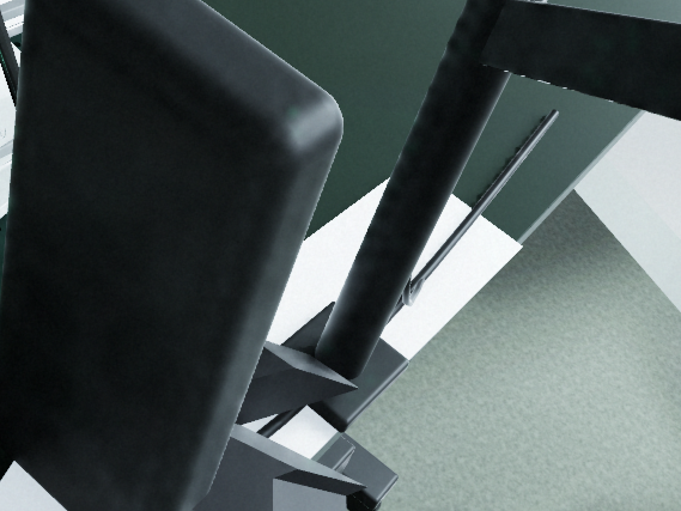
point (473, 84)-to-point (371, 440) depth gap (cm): 137.6
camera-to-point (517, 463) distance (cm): 187.9
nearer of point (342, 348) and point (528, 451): point (342, 348)
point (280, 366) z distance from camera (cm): 54.5
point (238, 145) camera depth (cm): 30.6
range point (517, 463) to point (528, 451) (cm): 4.0
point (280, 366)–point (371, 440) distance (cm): 130.8
